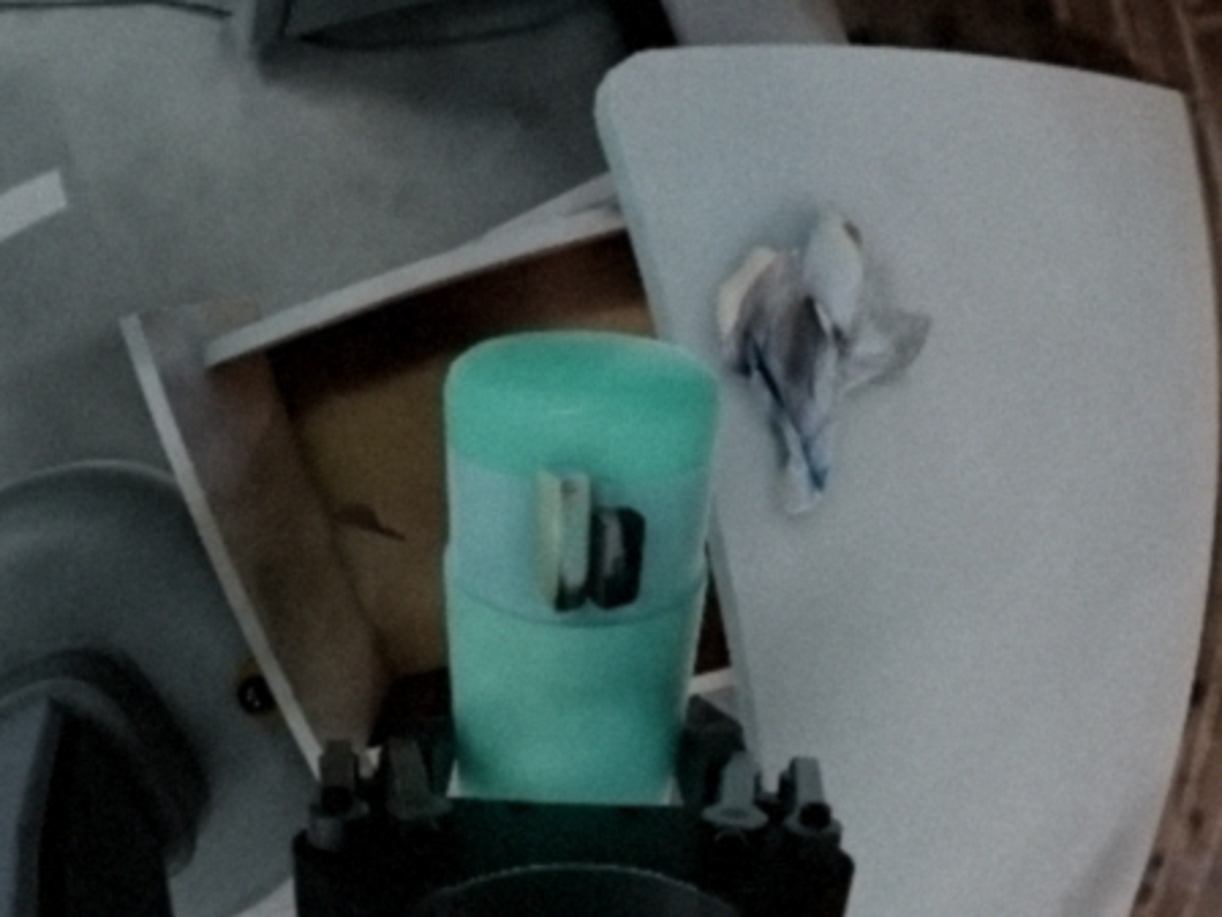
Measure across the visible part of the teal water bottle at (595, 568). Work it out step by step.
Actual size ≈ 6.1 cm
Edges: (444, 568), (706, 568)
Size in pixels = 706 - 444 = 262 px
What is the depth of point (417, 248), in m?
0.905
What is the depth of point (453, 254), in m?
0.380
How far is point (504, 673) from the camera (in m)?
0.166
